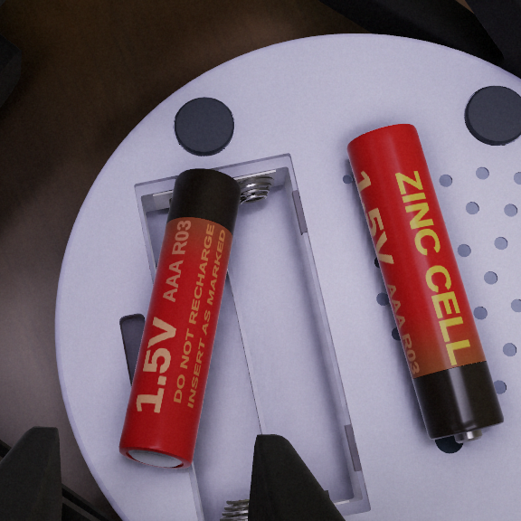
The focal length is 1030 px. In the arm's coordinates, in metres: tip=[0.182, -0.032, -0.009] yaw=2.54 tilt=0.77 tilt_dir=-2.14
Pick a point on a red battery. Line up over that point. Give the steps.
Red battery: at (170, 421)
Going straight down, the gripper lands at: (165, 470)
Offset right in the picture ~ 0.001 m
Offset up in the picture ~ 0.007 m
Picture right, in the arm's axes = (cos(yaw), sin(yaw)) = (cos(2.54), sin(2.54)) = (-0.824, 0.566)
Picture up, in the arm's axes = (-sin(yaw), cos(yaw)) = (-0.566, -0.824)
Move = offset right * picture right + offset up * picture up = 0.001 * (-0.824, 0.566) + 0.007 * (-0.566, -0.824) = (-0.005, -0.005) m
Goal = tip + move = (0.182, -0.032) + (-0.005, -0.005) = (0.177, -0.037) m
Length of the move = sqrt((-0.005)**2 + (-0.005)**2) = 0.007 m
Lined up already (within 0.02 m)? 0.007 < 0.02, so yes
